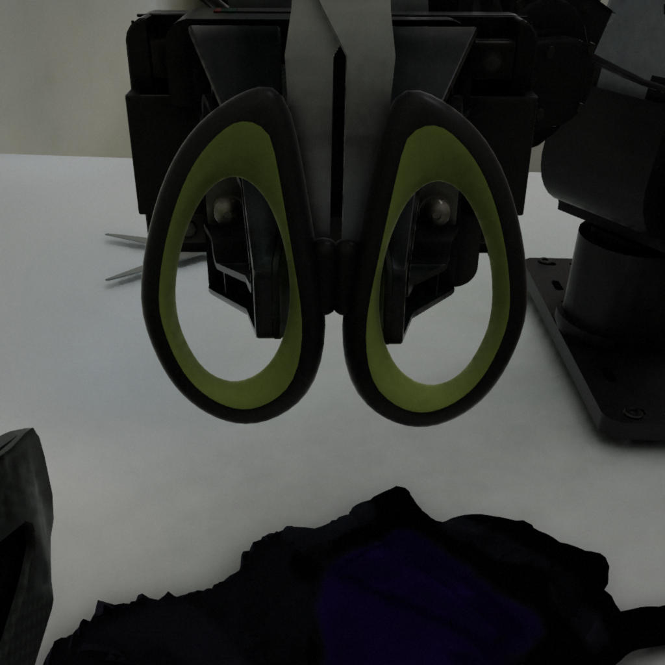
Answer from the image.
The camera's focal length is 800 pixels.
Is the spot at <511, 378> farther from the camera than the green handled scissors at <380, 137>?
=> yes
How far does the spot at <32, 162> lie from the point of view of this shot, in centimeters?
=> About 76.1 centimeters.
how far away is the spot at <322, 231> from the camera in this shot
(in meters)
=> Roughly 0.134 meters.
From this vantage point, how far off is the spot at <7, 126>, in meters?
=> 0.903 meters.
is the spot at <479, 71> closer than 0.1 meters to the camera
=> no
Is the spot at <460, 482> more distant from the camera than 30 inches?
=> no
